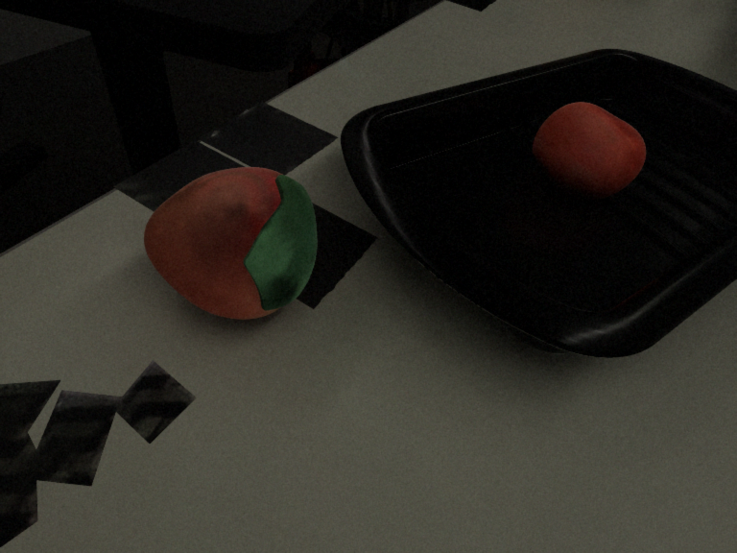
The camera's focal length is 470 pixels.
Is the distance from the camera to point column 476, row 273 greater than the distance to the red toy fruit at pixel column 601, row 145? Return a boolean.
False

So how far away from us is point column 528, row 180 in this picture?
Around 24.5 cm.

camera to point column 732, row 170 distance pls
Around 27.5 cm.

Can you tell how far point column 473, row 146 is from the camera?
Around 26.1 cm.

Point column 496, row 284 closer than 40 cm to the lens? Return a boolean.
True

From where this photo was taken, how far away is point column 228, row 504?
Around 13.1 cm.

